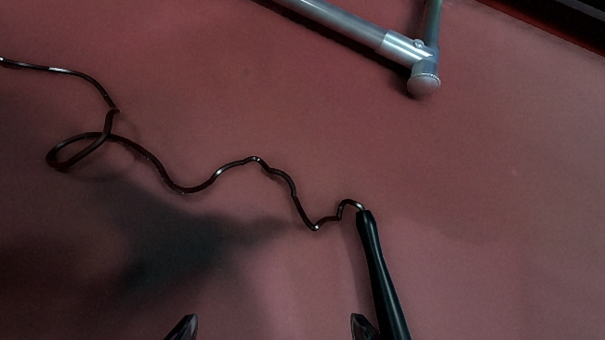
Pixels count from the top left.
- How far ahead along the tool axis is the black handle at (382, 284) from the TCP?
- Approx. 9.0 centimetres.
- From the tips of the fingers, how far forward along the approach axis is the dark brown jump rope at (321, 222)?
- Approx. 10.9 centimetres.
- Robot self-check: advance 21 centimetres in gripper direction; still short of the spot at (511, 248)?
- No.
- Lateral shift needed to align the end effector with the black handle at (382, 284)?
- Right 7.5 centimetres.
- need to line the fingers up with the dark brown jump rope at (321, 222), which way, left or right?
- Right.
- Could you tell me how far to the left or right the spot at (511, 248) is from the fingers?
- Right 22.2 centimetres.
